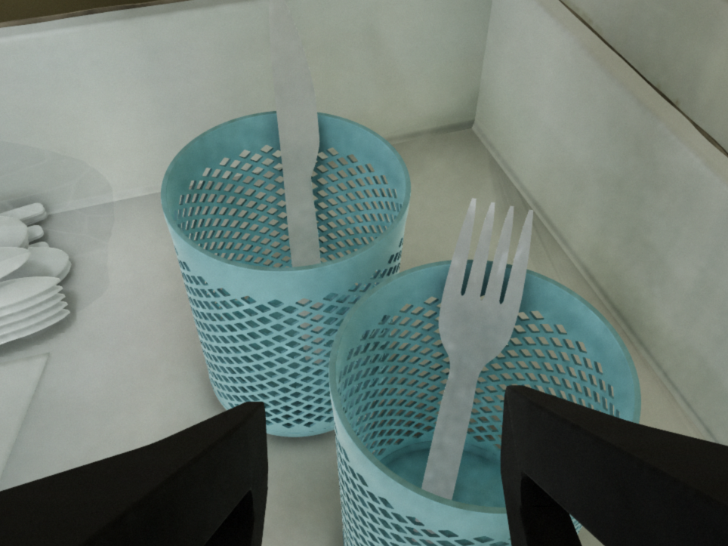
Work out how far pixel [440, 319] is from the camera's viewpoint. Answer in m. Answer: 0.267 m
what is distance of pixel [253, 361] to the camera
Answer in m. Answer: 0.301 m
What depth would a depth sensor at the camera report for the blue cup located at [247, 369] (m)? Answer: 0.308 m
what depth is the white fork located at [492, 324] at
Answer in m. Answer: 0.263 m
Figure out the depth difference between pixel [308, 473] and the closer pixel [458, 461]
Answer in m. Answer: 0.052 m
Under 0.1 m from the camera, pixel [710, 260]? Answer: no
